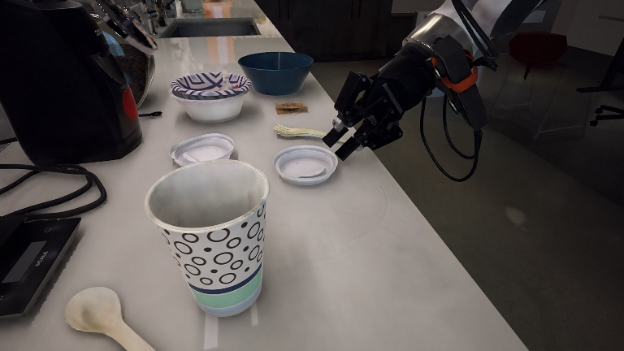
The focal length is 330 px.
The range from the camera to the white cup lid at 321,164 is 49 centimeters.
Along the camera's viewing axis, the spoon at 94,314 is 28 centimeters out.
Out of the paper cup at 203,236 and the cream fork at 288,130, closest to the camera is the paper cup.
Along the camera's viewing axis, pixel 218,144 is 54 centimeters out.
